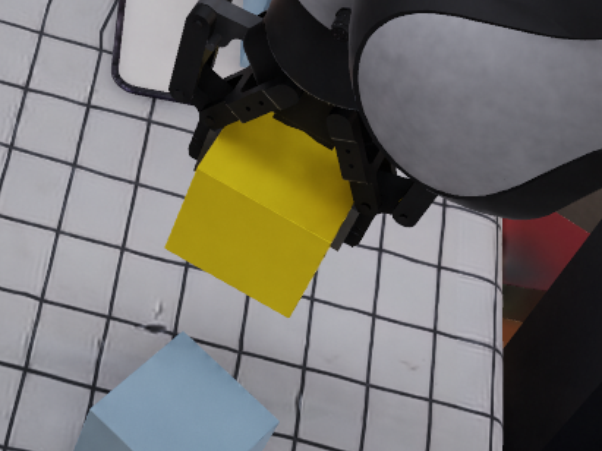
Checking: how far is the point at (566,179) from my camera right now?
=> 52.8 cm
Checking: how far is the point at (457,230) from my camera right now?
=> 107.4 cm
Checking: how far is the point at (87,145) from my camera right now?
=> 102.8 cm
